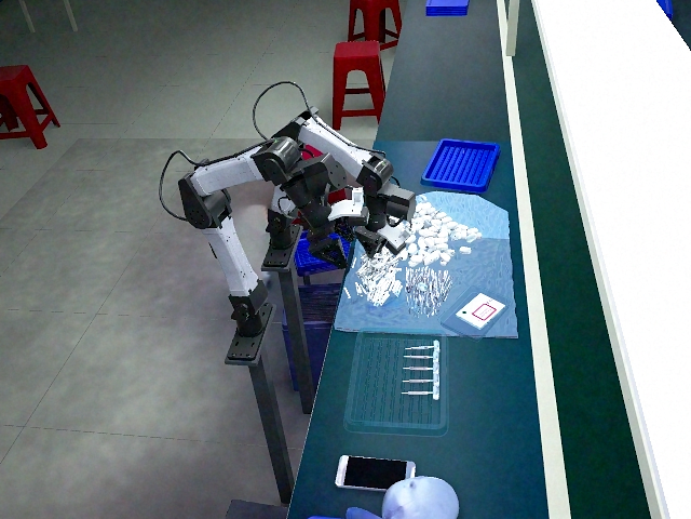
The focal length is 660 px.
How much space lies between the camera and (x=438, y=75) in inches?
112.15

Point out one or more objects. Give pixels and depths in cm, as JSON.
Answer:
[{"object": "blue tray", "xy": [479, 160], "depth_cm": 224.3}, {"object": "clear tray", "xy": [391, 409], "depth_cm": 143.4}, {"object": "white phone", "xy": [375, 471], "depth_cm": 131.1}]

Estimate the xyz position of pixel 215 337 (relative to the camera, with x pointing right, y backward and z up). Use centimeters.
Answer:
(-54.3, -273.7, -32.7)

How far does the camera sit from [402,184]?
217.0cm

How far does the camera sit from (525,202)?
203.2cm

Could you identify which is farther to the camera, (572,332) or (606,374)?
(572,332)

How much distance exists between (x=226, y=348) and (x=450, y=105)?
1.33 meters

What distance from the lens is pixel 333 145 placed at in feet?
5.22

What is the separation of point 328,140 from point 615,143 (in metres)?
0.65

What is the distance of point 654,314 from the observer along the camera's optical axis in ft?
3.26

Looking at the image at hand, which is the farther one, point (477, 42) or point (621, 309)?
point (477, 42)

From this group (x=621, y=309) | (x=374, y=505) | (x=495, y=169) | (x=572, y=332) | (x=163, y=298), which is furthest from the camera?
(x=163, y=298)

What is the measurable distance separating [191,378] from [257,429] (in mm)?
387

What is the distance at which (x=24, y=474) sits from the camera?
2274mm

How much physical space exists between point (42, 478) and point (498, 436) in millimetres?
1669

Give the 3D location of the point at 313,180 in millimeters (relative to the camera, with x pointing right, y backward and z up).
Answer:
(-61, -1255, 152)

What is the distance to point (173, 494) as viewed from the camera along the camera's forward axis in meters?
2.17

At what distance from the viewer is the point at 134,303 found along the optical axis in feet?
9.69
